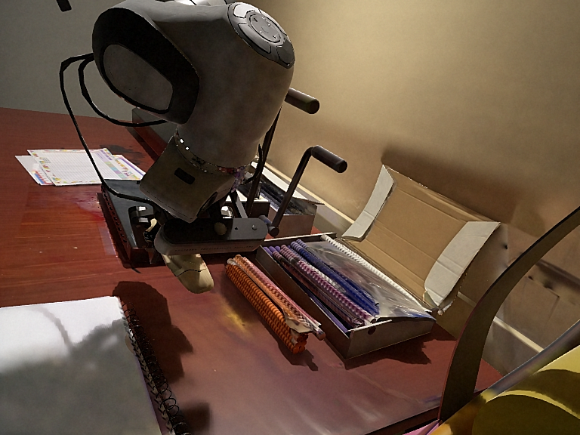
<question>Which is the far one, the dark strap at 455,389 or pixel 198,238?</question>
<answer>pixel 198,238</answer>
<question>Which is the far one, the white planner at 167,430 or the clear plastic bag at 402,310?</question>
<answer>the clear plastic bag</answer>
<question>Which is the far one, the orange spiral coils at 267,299 or pixel 356,190?</question>
<answer>pixel 356,190</answer>
<question>Which is the far one, pixel 360,51 or pixel 550,247?</question>
<answer>pixel 360,51</answer>
